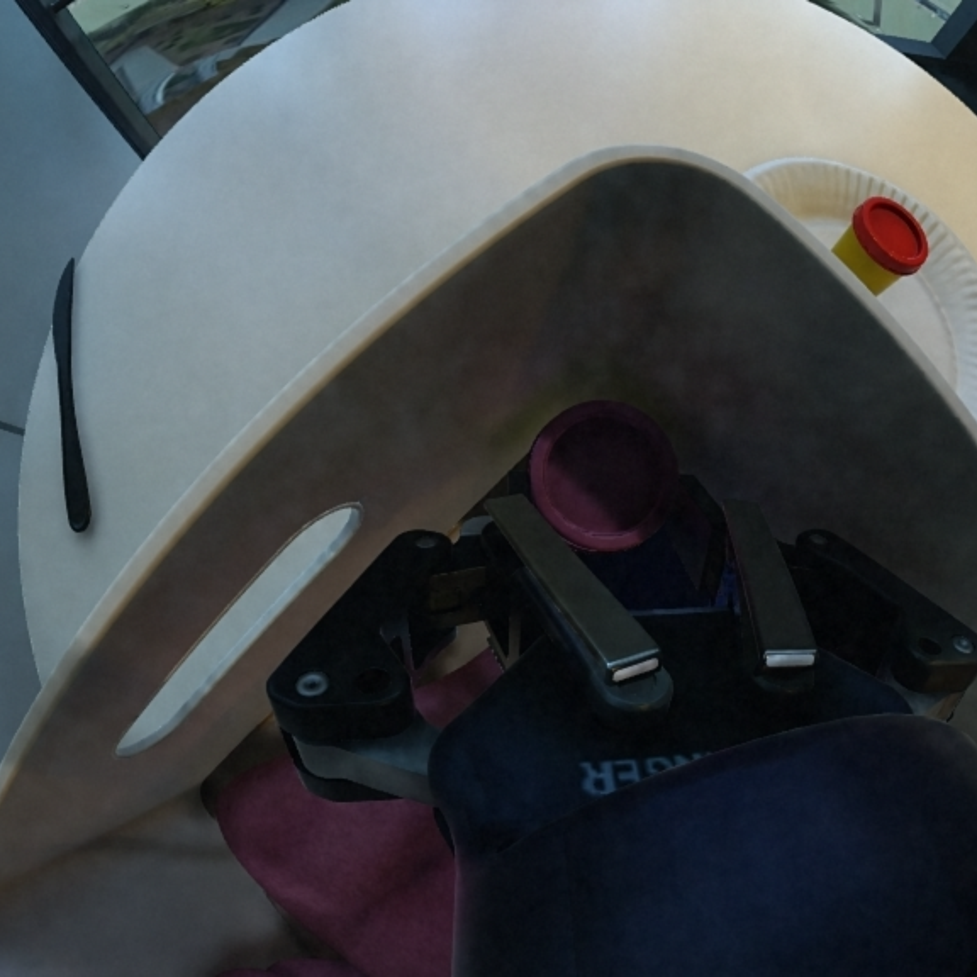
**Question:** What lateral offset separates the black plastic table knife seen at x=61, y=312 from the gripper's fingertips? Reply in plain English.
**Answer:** Something like 31 cm to the left.

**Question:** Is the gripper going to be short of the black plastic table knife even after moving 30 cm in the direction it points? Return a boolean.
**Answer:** False

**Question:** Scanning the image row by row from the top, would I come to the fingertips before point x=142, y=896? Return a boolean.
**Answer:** True.

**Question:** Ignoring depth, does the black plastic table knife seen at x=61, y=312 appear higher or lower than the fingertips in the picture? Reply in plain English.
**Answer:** The black plastic table knife seen at x=61, y=312 is higher in the picture.

